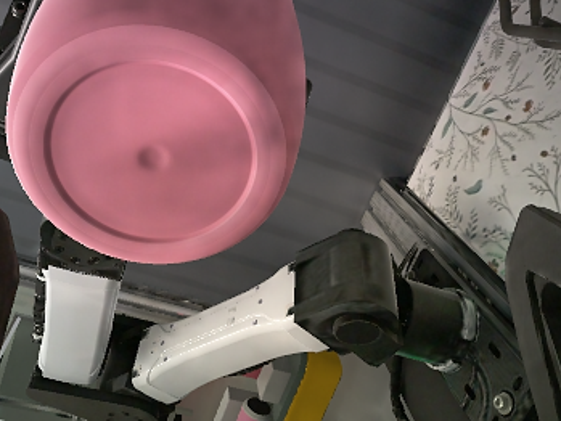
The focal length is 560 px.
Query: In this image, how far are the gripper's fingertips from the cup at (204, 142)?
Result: 2.3 centimeters
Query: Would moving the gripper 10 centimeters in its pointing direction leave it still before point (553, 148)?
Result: yes
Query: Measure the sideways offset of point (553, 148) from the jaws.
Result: right: 23.5 centimeters
